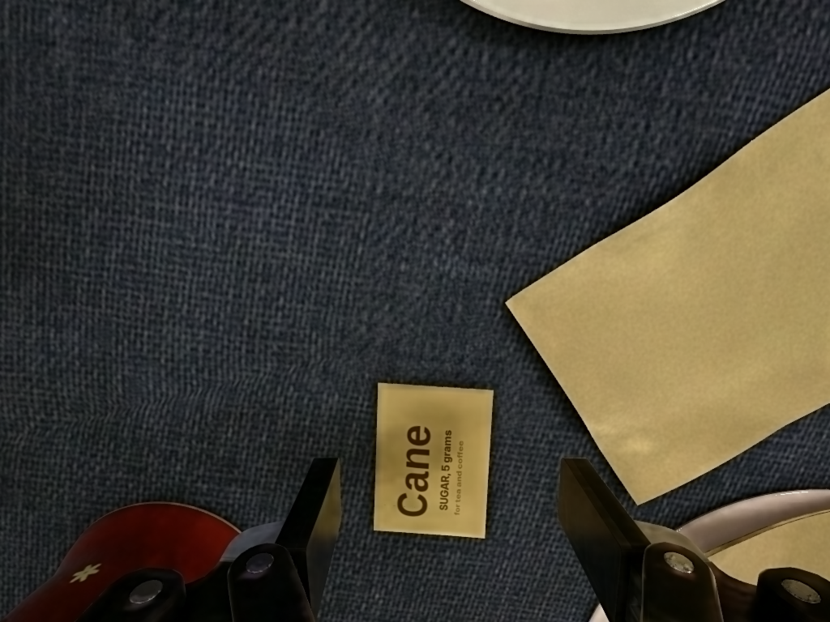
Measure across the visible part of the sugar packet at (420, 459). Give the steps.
True size ≈ 4.6 cm
Edge pixels: (376, 457), (488, 463)
Size in pixels = √((488 − 376)² + (463 − 457)²) = 112 px
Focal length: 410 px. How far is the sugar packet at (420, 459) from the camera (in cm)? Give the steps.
Distance = focal length × true size / size in pixels = 410 × 4.6 / 112 = 16.8 cm
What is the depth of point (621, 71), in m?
0.143
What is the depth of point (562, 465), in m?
0.124
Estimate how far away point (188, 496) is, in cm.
17.6
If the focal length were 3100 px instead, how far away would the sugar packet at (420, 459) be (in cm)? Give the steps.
Distance = focal length × true size / size in pixels = 3100 × 4.6 / 112 = 127.3 cm
